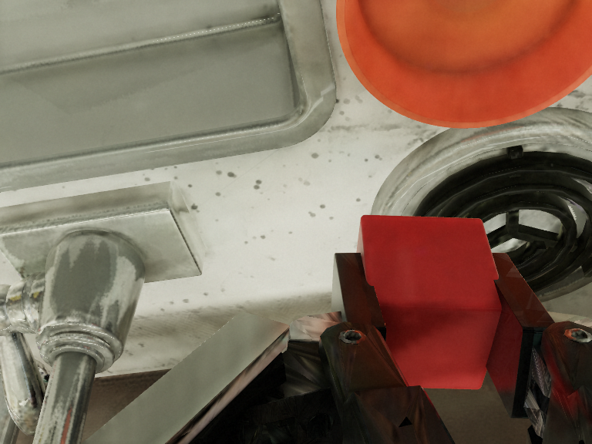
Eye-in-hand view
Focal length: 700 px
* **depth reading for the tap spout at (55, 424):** 27.6 cm
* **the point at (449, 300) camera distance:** 14.9 cm
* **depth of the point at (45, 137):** 32.6 cm
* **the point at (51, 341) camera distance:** 29.6 cm
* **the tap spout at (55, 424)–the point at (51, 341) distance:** 3.7 cm
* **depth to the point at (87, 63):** 35.4 cm
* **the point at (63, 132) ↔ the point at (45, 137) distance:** 0.9 cm
